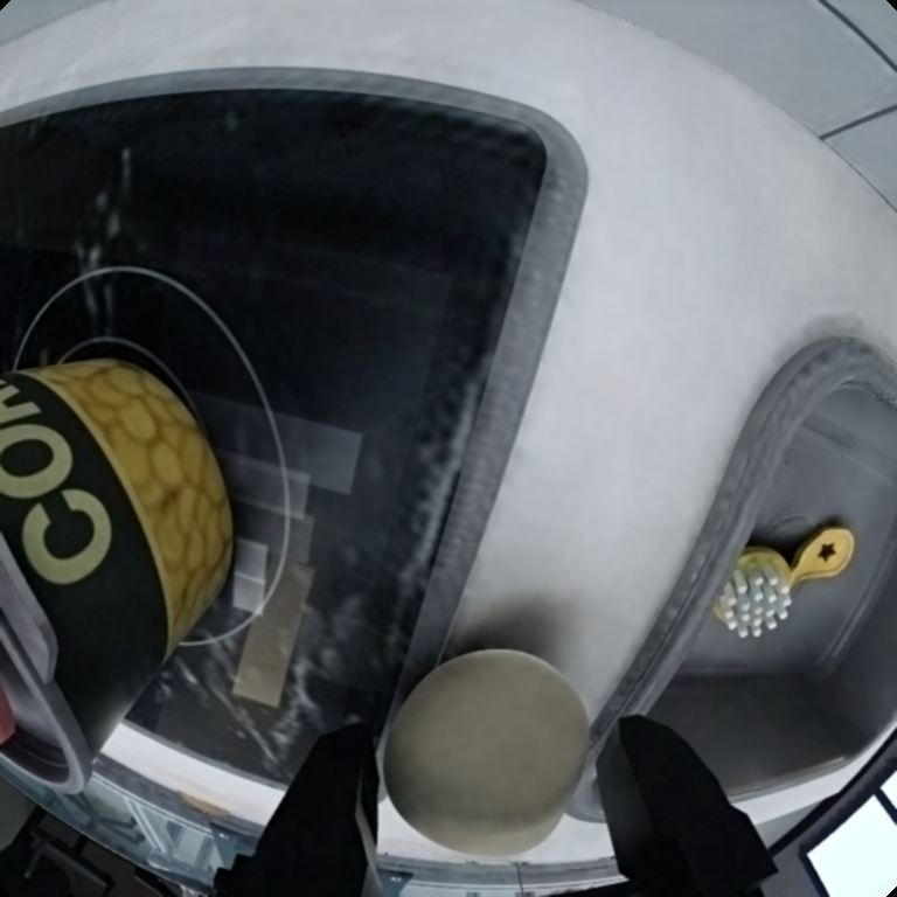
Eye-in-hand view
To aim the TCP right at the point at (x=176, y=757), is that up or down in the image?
down
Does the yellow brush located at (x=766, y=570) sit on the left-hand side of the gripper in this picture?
No.
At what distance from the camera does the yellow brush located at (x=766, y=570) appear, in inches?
5.5
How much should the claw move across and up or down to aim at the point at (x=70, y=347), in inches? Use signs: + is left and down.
[+3.7, -3.6]
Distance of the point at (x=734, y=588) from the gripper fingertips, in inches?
5.4
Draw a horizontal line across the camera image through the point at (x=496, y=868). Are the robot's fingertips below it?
No.
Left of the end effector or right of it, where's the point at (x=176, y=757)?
left
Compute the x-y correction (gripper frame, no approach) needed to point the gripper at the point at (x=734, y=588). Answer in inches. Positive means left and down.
[-4.5, +0.4]
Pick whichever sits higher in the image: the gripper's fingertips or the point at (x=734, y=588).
The point at (x=734, y=588).
